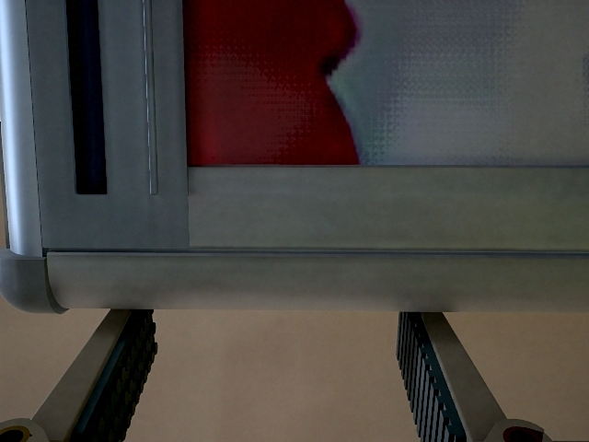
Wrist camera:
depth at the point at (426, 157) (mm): 124
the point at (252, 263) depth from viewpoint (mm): 126
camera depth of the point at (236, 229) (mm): 125
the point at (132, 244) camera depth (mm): 126
